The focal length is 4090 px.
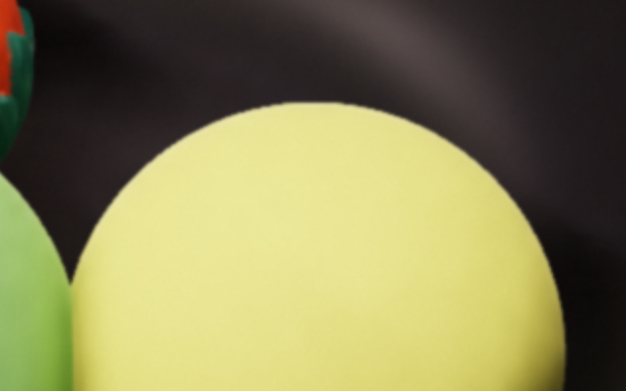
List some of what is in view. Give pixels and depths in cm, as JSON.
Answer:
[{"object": "yellow ball", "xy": [326, 384], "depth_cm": 45.9}]

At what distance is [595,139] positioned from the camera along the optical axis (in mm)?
525

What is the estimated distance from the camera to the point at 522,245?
1.566 feet

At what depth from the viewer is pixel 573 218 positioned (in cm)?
52.4

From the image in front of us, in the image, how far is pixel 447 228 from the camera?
1.536 feet

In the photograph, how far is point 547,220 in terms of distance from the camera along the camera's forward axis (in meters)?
0.53

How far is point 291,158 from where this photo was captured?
0.47 meters

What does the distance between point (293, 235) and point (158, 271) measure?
16mm

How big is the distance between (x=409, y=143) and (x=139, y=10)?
0.09 meters

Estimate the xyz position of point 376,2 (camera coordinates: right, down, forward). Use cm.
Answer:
(0.8, -2.6, 54.7)

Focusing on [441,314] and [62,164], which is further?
[62,164]

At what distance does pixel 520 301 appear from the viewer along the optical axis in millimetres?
472

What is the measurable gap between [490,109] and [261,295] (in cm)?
8.5

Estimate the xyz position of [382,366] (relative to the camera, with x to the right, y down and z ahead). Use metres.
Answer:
(0.008, 0.019, 0.460)

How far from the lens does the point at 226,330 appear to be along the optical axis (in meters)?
0.46

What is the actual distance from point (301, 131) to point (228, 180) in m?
0.01
